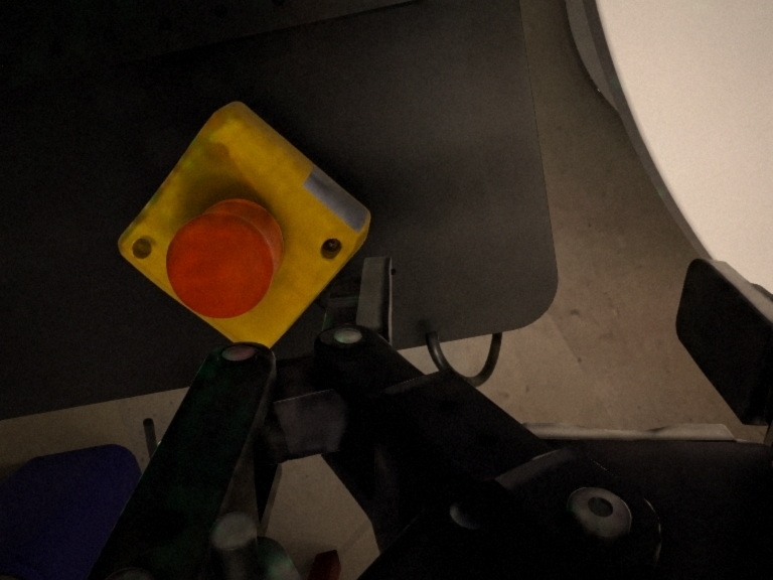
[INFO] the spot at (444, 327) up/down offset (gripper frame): Down: 9.2 cm
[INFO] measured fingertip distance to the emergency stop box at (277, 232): 11.6 cm
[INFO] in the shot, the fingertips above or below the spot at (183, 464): Above
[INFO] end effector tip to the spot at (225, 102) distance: 19.7 cm
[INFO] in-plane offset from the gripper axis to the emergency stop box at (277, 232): Left: 7.9 cm, down: 1.9 cm
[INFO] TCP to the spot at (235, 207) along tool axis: 7.5 cm
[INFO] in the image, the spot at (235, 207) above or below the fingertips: Above
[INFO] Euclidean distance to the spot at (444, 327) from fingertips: 16.9 cm
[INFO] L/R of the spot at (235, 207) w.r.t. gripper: Left
